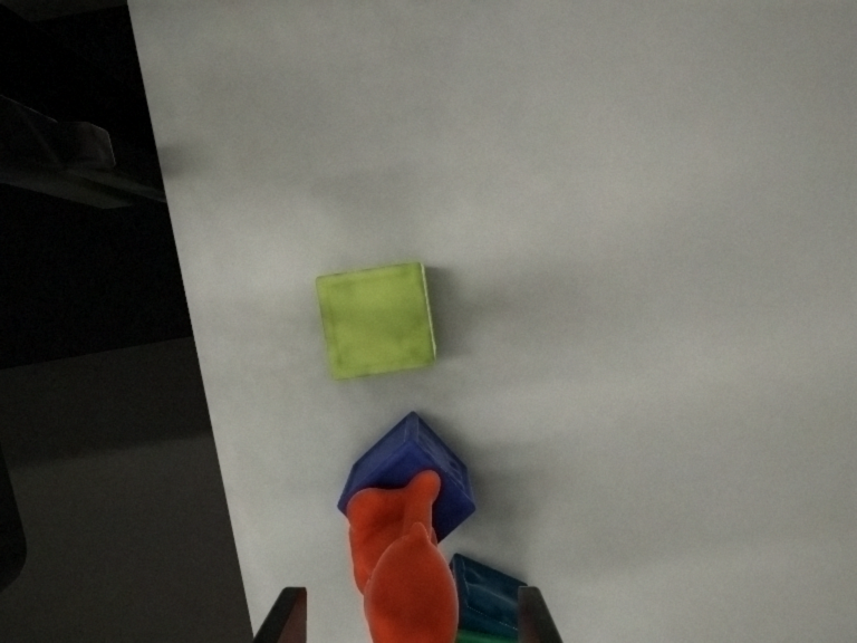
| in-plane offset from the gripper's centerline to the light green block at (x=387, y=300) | 1.5 centimeters to the left; 10.7 centimeters up |
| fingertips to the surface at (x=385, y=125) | 2.0 centimeters to the left; 21.6 centimeters up; 11.8 centimeters forward |
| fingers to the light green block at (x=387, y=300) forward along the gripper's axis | 7.5 centimeters |
